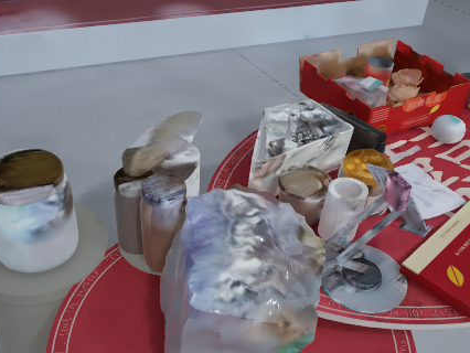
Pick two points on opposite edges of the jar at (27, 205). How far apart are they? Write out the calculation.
Actual span ≈ 21.6 cm
Opposite edges: (16, 150), (40, 271)
Span in pixels = sqrt((40 - 16)^2 + (271 - 150)^2) = 123 px
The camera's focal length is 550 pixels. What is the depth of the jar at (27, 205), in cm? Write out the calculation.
Depth = focal length * actual span / span in pixels = 550 * 21.6 / 123 = 96.6 cm
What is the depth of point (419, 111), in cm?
126.2
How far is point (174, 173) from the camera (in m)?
0.983
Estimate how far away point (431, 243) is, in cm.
94.5
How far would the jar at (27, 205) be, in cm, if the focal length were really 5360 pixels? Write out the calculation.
Depth = focal length * actual span / span in pixels = 5360 * 21.6 / 123 = 941.3 cm
